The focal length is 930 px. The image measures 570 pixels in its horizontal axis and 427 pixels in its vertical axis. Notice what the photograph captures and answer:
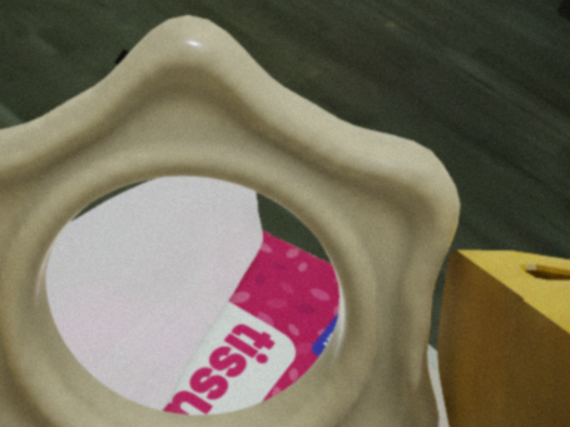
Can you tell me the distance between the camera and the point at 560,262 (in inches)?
3.25

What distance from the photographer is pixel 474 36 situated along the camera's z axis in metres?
1.816

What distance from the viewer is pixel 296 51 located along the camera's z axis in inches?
64.72

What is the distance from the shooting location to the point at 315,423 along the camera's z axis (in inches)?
3.64

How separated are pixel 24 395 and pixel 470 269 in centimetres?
4.5

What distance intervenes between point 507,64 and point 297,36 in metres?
0.408

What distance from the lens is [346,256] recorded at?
8.6cm

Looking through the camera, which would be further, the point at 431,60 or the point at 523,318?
the point at 431,60

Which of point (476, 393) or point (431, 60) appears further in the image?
point (431, 60)

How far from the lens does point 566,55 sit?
1.841 metres

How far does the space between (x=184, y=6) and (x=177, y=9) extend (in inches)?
0.71

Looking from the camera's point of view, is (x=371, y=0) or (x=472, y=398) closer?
(x=472, y=398)

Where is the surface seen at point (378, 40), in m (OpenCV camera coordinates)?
(0.173, -0.319, 1.731)

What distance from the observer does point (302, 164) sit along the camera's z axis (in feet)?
0.278

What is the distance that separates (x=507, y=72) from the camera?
175.0 cm

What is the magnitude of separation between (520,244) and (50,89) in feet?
2.465

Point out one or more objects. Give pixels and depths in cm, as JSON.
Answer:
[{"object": "cream nut ring", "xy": [197, 95], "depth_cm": 8.2}]

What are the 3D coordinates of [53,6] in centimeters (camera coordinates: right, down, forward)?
(-39.6, -35.4, 158.0)
